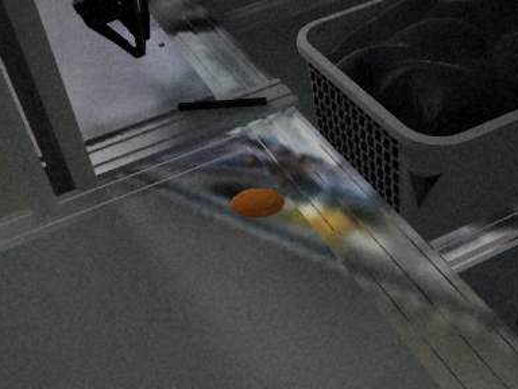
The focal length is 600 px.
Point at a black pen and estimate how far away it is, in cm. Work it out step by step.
Pixel: (223, 104)
Edge pixels: (178, 107), (267, 101)
Span in pixels = sqrt((267 - 178)^2 + (107 - 101)^2) = 89 px
Physical span: about 11.9 cm
Distance = focal length * physical span / span in pixels = 600 * 11.9 / 89 = 80.2 cm
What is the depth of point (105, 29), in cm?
73.1
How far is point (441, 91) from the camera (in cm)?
78.5
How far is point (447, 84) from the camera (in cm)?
78.7
